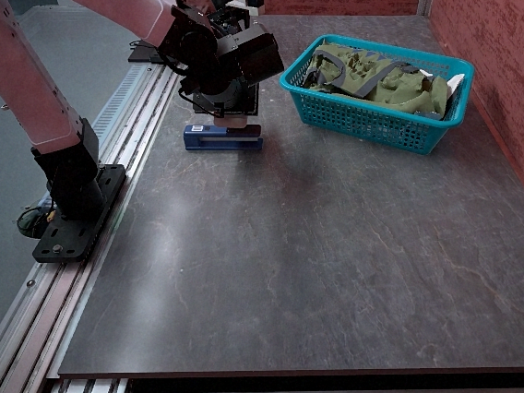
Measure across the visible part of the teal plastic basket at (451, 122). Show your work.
True span: about 35.6 cm
Opposite edges: (287, 69), (464, 112)
Span in the image = sqrt((464 - 287)^2 + (112 - 69)^2) = 182 px
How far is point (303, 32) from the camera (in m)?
1.215
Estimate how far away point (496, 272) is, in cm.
59.7
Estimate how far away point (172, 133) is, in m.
0.836
